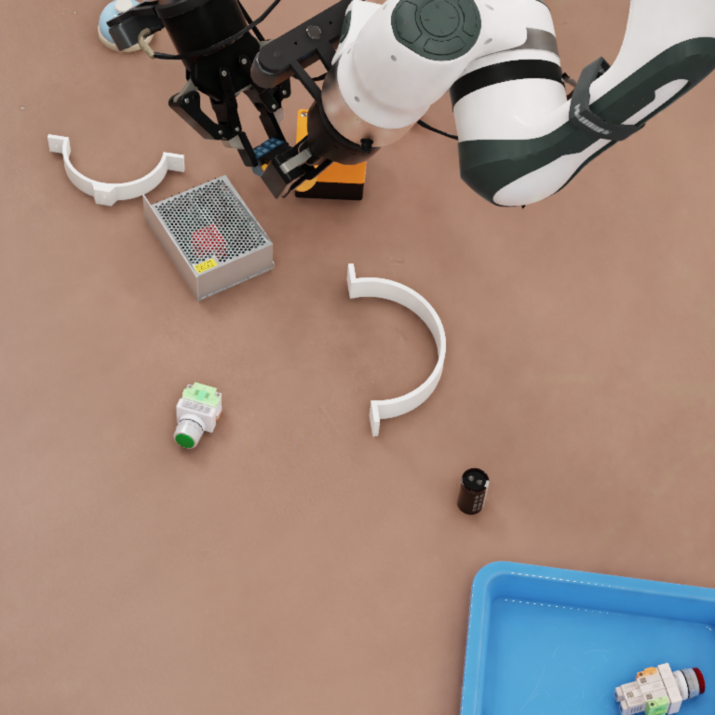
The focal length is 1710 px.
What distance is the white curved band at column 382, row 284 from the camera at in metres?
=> 1.80 metres
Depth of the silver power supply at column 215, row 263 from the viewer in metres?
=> 1.78 metres
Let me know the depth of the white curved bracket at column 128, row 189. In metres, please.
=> 1.86 metres
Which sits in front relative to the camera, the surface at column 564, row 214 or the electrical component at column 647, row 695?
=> The electrical component at column 647, row 695
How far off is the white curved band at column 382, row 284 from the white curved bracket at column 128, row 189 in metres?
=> 0.30 metres
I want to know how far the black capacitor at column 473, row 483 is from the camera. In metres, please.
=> 1.65 metres
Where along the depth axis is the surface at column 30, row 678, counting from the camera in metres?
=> 1.56 metres
